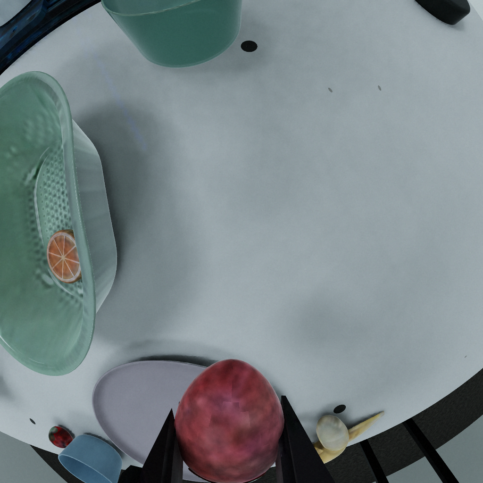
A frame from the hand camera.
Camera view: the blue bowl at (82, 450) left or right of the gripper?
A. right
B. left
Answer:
B
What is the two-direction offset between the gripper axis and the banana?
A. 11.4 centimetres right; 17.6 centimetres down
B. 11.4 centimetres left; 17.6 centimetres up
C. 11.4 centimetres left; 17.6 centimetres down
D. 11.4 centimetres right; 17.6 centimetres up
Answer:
A
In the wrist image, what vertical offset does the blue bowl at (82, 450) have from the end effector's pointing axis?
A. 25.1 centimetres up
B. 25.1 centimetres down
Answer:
B
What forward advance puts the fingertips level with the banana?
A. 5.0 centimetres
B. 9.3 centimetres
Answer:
B
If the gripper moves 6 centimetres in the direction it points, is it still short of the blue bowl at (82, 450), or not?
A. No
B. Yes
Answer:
B
